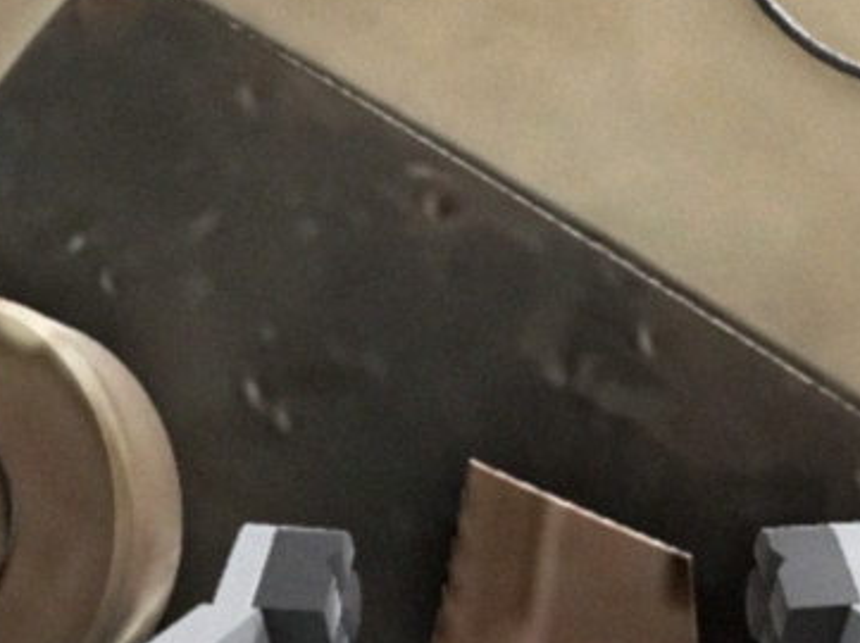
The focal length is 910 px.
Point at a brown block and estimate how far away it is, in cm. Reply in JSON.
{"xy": [589, 601], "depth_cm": 11.9}
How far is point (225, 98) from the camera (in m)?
0.156
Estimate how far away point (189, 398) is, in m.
0.143
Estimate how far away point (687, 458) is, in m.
0.140
